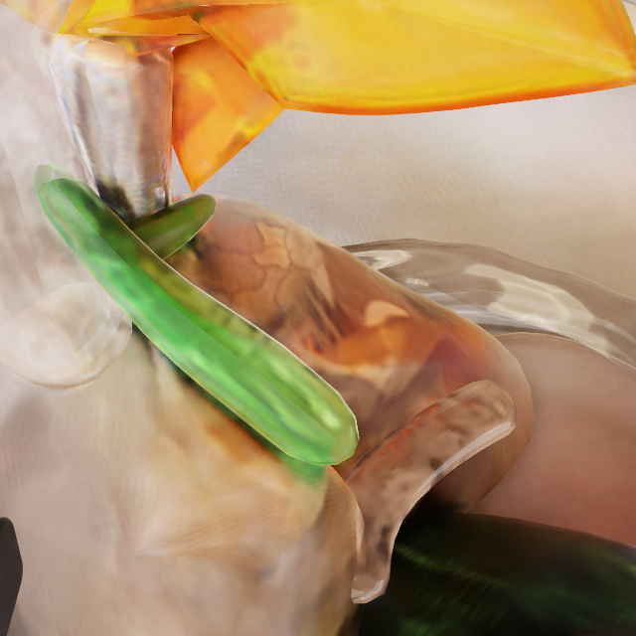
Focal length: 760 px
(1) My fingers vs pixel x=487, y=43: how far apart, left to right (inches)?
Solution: Right 1.1 in
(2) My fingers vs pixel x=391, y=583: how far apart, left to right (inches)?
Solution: Right 0.8 in
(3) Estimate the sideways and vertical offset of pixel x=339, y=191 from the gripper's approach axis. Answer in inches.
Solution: Right 0.2 in / down 1.7 in
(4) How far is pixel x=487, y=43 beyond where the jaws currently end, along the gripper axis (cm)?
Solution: 7.3 cm
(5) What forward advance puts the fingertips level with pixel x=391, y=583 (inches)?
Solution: 4.6 in
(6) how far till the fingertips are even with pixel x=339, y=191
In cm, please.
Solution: 28.3 cm
